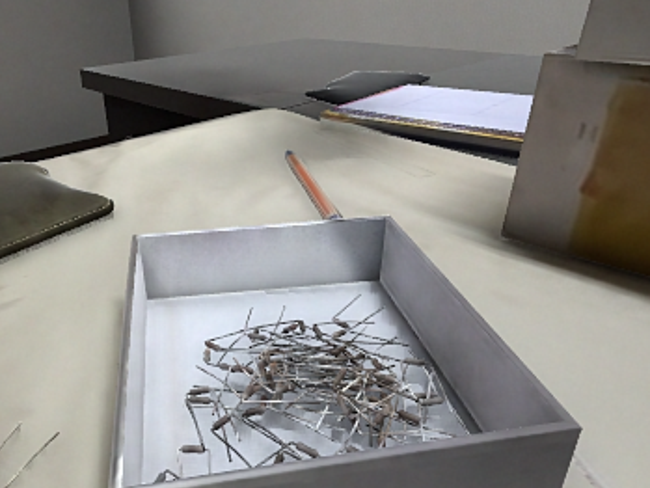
Query: What's the distance from my viewpoint to the spot at pixel [520, 336], in cm? Roughly is fine. Tell me briefly.
Result: From the lens, the spot at pixel [520, 336] is about 23 cm away.
Query: Does the gap between the lens and the spot at pixel [306, 176] exceed 26 cm?
Result: Yep
Query: Based on this photo, what's the distance between the spot at pixel [602, 351] and the spot at pixel [270, 142], in cm? Roughly is fine. Tell me briefly.
Result: Between the spot at pixel [602, 351] and the spot at pixel [270, 142], the distance is 31 cm.
Query: what is distance of the spot at pixel [637, 302] to the camera
In cm, please. Roughly is fine. Tell me briefly.
Result: The distance from the camera to the spot at pixel [637, 302] is 25 cm.
